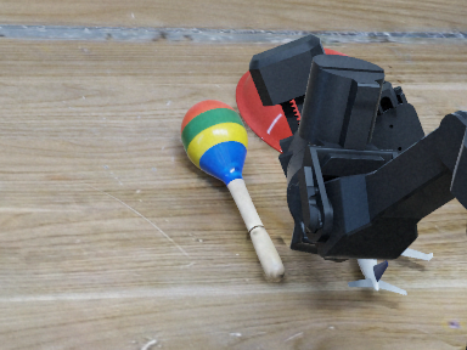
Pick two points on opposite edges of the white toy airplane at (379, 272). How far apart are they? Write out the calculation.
True size ≈ 2.4 cm
Edge pixels: (377, 290), (381, 262)
Size in the image = √((381 - 377)² + (290 - 262)²) = 28 px
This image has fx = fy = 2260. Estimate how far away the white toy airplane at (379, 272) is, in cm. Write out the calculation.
Depth = focal length × true size / size in the image = 2260 × 2.4 / 28 = 193.7 cm
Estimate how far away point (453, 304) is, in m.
1.979
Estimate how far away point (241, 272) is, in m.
1.921
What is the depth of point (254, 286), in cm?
191.3
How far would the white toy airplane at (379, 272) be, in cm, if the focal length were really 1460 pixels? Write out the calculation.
Depth = focal length × true size / size in the image = 1460 × 2.4 / 28 = 125.1 cm
